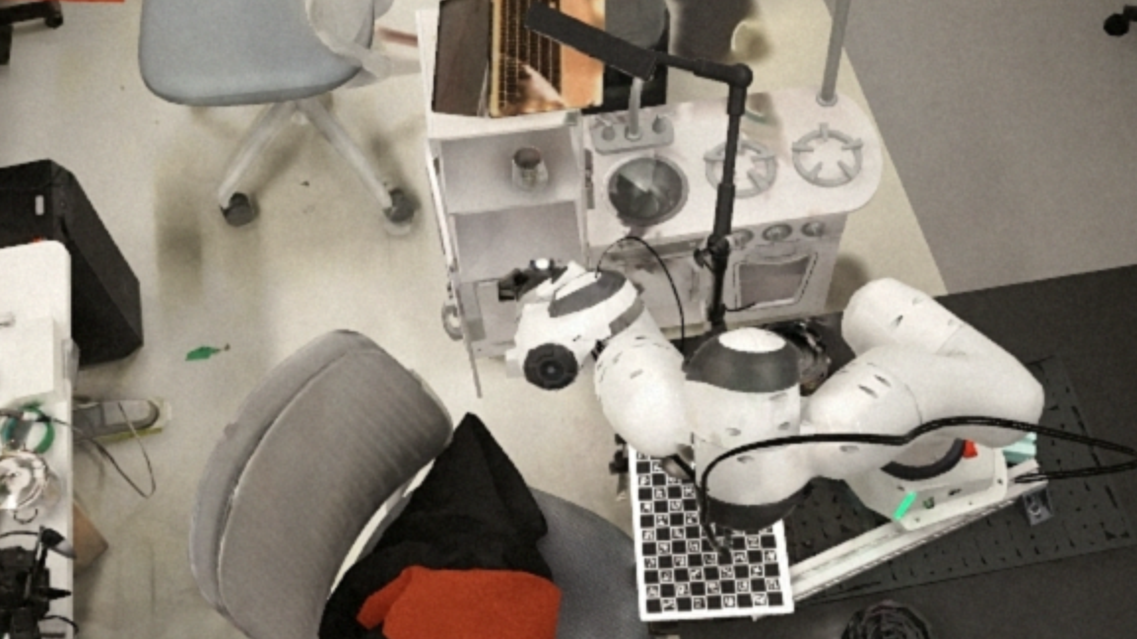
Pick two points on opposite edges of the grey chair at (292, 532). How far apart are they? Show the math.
Physical size ≈ 43.9 cm
Opposite edges: (247, 636), (375, 343)
Size in pixels = √((375 − 247)² + (636 − 343)²) = 320 px
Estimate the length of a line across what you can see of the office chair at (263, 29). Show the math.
Physical size ≈ 49.7 cm
Opposite edges: (138, 37), (374, 22)
Size in pixels = √((374 − 138)² + (37 − 22)²) = 236 px
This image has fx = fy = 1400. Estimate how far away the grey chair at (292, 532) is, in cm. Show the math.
Distance = focal length × physical size / size in pixels = 1400 × 43.9 / 320 = 192.1 cm
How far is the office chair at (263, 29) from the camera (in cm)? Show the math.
Distance = focal length × physical size / size in pixels = 1400 × 49.7 / 236 = 294.8 cm
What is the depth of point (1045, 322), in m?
2.14
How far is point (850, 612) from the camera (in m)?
1.93
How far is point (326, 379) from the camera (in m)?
1.97
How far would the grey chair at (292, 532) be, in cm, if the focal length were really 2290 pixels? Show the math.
Distance = focal length × physical size / size in pixels = 2290 × 43.9 / 320 = 314.2 cm
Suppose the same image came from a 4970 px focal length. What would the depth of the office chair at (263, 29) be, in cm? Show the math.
Distance = focal length × physical size / size in pixels = 4970 × 49.7 / 236 = 1046.6 cm
